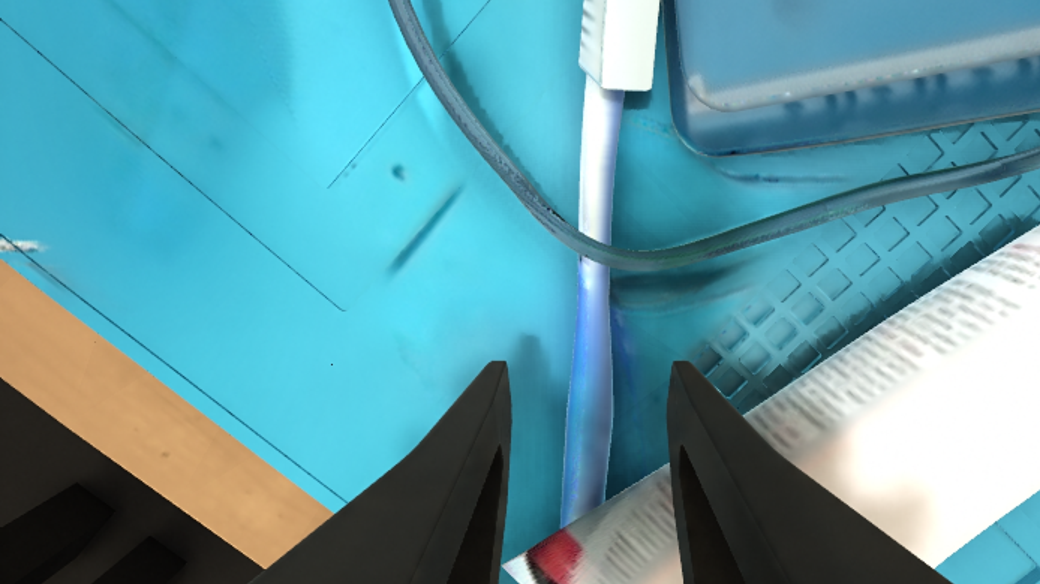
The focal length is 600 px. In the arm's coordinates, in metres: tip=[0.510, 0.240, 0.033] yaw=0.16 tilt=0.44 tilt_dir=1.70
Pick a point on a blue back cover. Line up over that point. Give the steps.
Blue back cover: pixel (979, 93)
Where the gripper would land: (587, 362)
Gap right in the picture ≈ 0.071 m
Gap up in the picture ≈ 0.052 m
Picture right, in the arm's axes = (cos(yaw), sin(yaw)) = (cos(0.16), sin(0.16)) = (0.987, 0.159)
Picture up, in the arm's axes = (-sin(yaw), cos(yaw)) = (-0.159, 0.987)
Move = gap right * picture right + gap up * picture up = 0.071 * (0.987, 0.159) + 0.052 * (-0.159, 0.987) = (0.062, 0.063) m
New position = tip + move = (0.510, 0.240) + (0.062, 0.063) = (0.572, 0.303) m
Length of the move = sqrt(0.062^2 + 0.063^2) = 0.088 m
Lined up before the move (within 0.02 m)? 0.088 >= 0.02, so no
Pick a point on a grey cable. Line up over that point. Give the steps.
Grey cable: pixel (944, 178)
Where the gripper would land: (587, 362)
Gap right in the picture ≈ 0.074 m
Gap up in the picture ≈ 0.037 m
Picture right, in the arm's axes = (cos(yaw), sin(yaw)) = (cos(0.16), sin(0.16)) = (0.987, 0.159)
Picture up, in the arm's axes = (-sin(yaw), cos(yaw)) = (-0.159, 0.987)
Move = gap right * picture right + gap up * picture up = 0.074 * (0.987, 0.159) + 0.037 * (-0.159, 0.987) = (0.067, 0.048) m
New position = tip + move = (0.510, 0.240) + (0.067, 0.048) = (0.577, 0.288) m
Length of the move = sqrt(0.067^2 + 0.048^2) = 0.082 m
Lined up before the move (within 0.02 m)? 0.082 >= 0.02, so no
